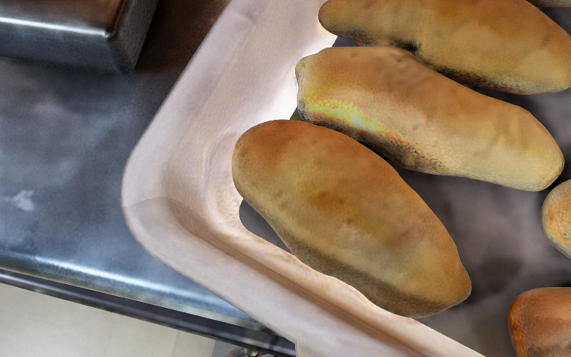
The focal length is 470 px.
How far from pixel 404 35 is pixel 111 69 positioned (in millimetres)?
191

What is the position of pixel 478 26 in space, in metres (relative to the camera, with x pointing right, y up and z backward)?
(0.103, 0.082, -0.250)

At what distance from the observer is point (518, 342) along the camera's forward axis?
222 millimetres

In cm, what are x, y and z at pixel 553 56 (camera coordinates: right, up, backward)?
(14.5, 6.6, -25.2)

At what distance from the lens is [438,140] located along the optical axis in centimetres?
24.5

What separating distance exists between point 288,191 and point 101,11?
6.64 inches

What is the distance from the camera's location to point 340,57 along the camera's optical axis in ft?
0.865

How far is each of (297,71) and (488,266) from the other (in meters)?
0.154

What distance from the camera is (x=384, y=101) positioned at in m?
0.251

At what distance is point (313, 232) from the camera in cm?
22.2

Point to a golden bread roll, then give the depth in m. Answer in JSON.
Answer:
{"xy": [410, 124], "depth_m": 0.247}

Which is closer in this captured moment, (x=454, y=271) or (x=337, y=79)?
(x=454, y=271)

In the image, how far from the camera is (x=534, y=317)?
8.59 inches

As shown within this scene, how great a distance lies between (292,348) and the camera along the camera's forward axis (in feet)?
1.152

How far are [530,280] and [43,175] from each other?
0.295 m

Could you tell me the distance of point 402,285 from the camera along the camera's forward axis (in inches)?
8.53

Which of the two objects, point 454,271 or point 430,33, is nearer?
point 454,271

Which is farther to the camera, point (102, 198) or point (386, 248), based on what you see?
point (102, 198)
